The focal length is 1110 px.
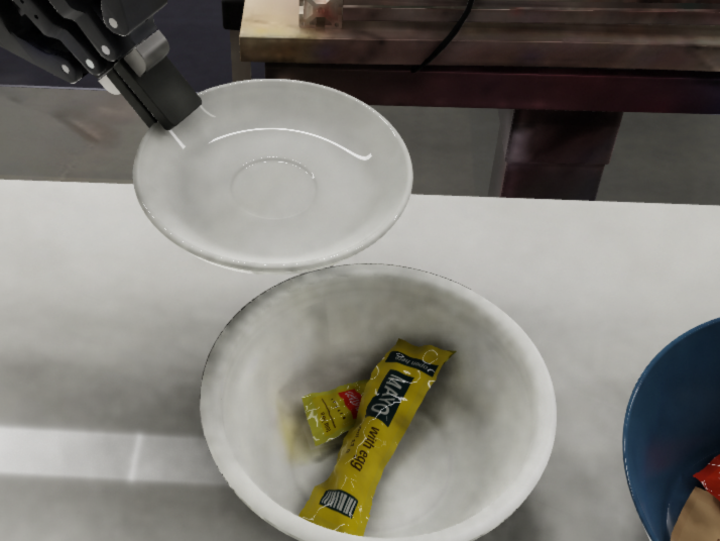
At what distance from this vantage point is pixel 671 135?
6.622 feet

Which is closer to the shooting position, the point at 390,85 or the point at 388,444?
the point at 388,444

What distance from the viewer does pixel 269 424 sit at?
0.53 metres

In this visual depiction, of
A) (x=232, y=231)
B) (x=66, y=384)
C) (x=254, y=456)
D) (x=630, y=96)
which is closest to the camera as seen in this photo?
(x=232, y=231)

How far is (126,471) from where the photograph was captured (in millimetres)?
510

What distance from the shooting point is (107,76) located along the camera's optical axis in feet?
1.59

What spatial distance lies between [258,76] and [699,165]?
826 mm

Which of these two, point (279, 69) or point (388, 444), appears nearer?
point (388, 444)

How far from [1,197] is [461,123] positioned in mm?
1465

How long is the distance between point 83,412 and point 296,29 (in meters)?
0.50

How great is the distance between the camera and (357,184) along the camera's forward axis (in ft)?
1.60

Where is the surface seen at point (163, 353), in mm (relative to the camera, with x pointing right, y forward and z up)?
(-99, 557, -42)

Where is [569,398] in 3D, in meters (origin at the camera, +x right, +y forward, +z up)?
(0.102, 0.549, -0.062)

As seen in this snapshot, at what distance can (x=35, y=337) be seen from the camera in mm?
561

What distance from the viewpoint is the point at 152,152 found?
0.48 meters

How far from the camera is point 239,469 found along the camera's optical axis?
1.482 feet

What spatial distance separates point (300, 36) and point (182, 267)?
0.39 metres
